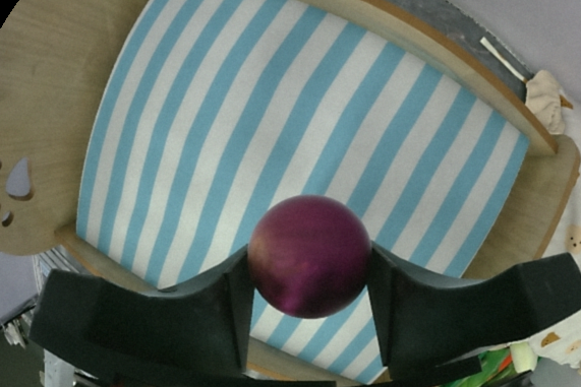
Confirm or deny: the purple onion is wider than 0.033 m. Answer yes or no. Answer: yes
